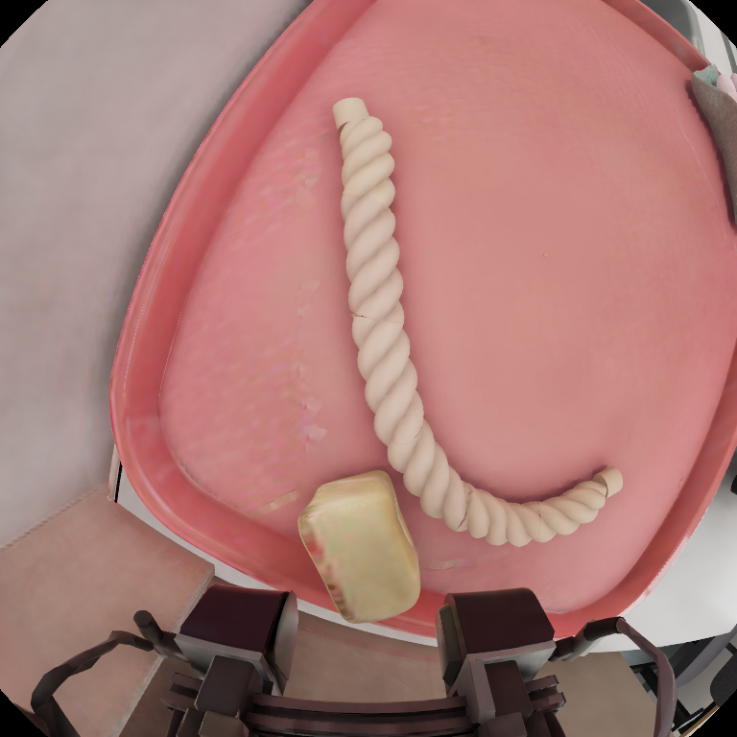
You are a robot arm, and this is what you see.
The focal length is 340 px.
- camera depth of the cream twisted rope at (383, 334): 9.9 cm
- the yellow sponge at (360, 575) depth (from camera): 9.7 cm
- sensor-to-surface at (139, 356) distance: 11.0 cm
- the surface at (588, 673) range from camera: 14.9 cm
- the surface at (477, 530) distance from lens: 10.3 cm
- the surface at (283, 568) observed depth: 11.8 cm
